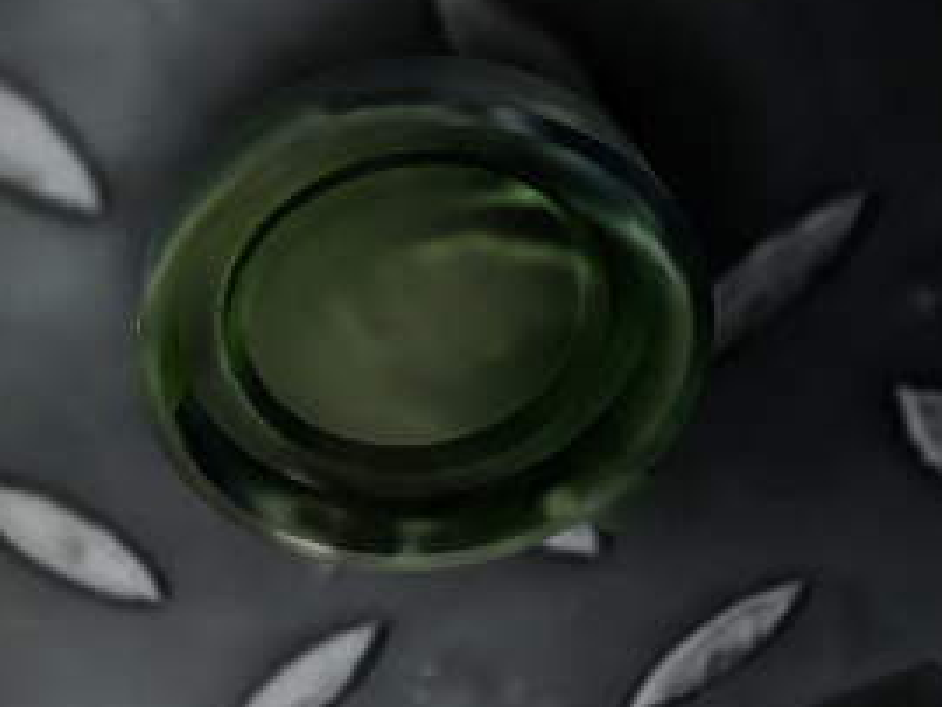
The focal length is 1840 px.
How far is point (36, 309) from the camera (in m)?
0.169
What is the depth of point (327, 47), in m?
0.154
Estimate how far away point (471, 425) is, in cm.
17.6
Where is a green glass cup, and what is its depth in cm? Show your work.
Position in the image: (292, 355)
Opposite edges: (140, 313), (714, 313)
Size in the image = 714 - 140 = 574 px
Real size ≈ 5.0 cm
Depth = focal length × real size / size in the image = 1840 × 5.0 / 574 = 16.0 cm
